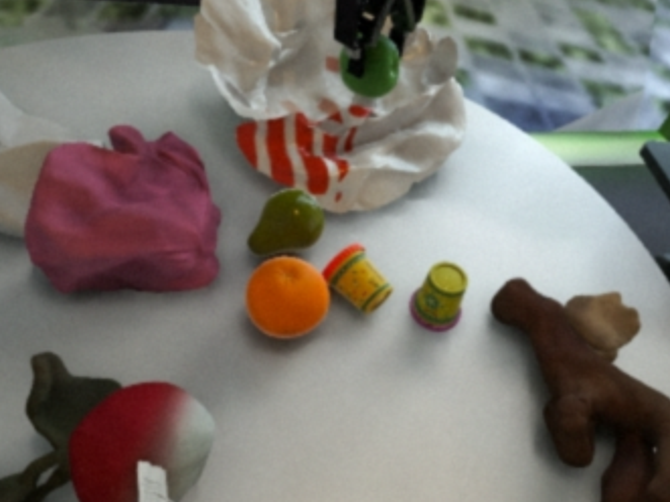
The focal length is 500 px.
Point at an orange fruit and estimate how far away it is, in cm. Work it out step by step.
Location: (284, 290)
Edges: (245, 297), (329, 297)
Size in the image = 329 - 245 = 84 px
Actual size ~ 7.2 cm
Distance = focal length * actual size / size in the image = 500 * 7.2 / 84 = 42.9 cm
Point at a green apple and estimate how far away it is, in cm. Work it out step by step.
Location: (381, 84)
Edges: (342, 78), (400, 60)
Size in the image = sqrt((400 - 342)**2 + (78 - 60)**2) = 61 px
Actual size ~ 7.9 cm
Distance = focal length * actual size / size in the image = 500 * 7.9 / 61 = 64.8 cm
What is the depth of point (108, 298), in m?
0.449
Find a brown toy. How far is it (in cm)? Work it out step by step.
Location: (585, 385)
Edges: (548, 428), (643, 384)
Size in the image = sqrt((643 - 548)**2 + (428 - 384)**2) = 105 px
Actual size ~ 8.6 cm
Distance = focal length * actual size / size in the image = 500 * 8.6 / 105 = 41.0 cm
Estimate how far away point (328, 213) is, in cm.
56.9
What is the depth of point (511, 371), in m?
0.467
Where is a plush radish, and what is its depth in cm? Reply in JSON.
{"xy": [102, 442], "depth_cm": 27.8}
